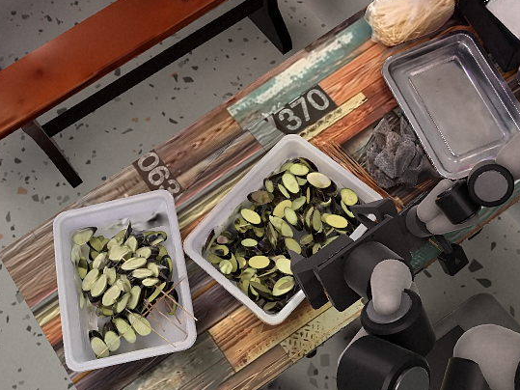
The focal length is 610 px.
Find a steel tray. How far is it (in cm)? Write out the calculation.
Pixel: (453, 119)
Edges: (412, 125), (500, 75)
Size in the image = sqrt((500 - 412)^2 + (125 - 75)^2) = 101 px
Actual size: about 21.0 cm
Distance from the camera = focal length * actual size / size in the image = 610 * 21.0 / 101 = 126.8 cm
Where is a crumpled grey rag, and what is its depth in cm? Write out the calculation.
Pixel: (401, 163)
Edges: (366, 152), (422, 152)
Size in the image = 422 - 366 = 56 px
Actual size: about 11.1 cm
Distance from the camera = focal length * actual size / size in the image = 610 * 11.1 / 56 = 120.9 cm
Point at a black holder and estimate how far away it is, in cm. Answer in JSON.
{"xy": [503, 41], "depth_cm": 120.5}
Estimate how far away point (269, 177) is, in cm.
118.6
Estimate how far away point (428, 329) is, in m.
0.551
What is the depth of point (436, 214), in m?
0.981
